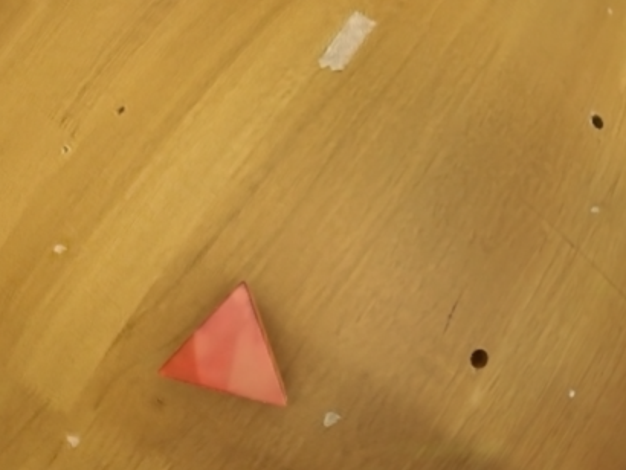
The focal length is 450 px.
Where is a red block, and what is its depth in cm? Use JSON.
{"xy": [235, 348], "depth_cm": 15.3}
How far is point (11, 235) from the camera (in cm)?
19.6
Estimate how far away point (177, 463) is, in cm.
18.8
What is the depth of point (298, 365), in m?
0.192
